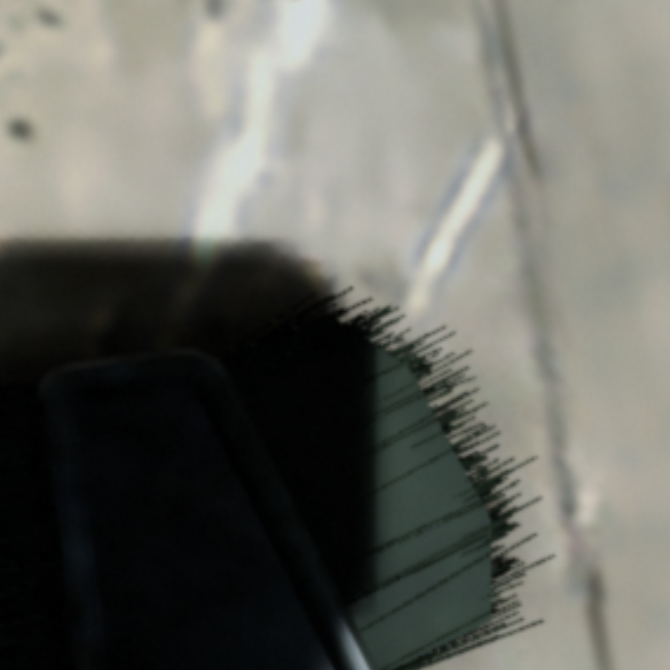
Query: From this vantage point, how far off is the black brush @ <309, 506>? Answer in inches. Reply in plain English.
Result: The distance between the lens and the black brush @ <309, 506> is 3.8 inches.
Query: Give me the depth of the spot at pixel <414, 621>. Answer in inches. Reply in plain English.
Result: From the lens, the spot at pixel <414, 621> is about 3.7 inches away.
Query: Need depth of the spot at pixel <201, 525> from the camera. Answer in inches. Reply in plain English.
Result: The image puts the spot at pixel <201, 525> at a depth of 3.7 inches.
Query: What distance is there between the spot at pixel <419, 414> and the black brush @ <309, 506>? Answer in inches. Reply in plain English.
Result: The direct distance between the spot at pixel <419, 414> and the black brush @ <309, 506> works out to 0.6 inches.
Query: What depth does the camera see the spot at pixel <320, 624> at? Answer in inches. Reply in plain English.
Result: The spot at pixel <320, 624> sits 3.7 inches from the camera.
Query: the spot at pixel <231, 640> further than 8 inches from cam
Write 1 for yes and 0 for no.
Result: 0
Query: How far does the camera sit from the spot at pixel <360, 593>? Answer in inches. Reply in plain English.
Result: The spot at pixel <360, 593> appears at a camera distance of 3.7 inches.
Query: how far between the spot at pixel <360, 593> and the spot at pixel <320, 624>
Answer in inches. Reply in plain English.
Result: The direct distance between the spot at pixel <360, 593> and the spot at pixel <320, 624> works out to 0.2 inches.
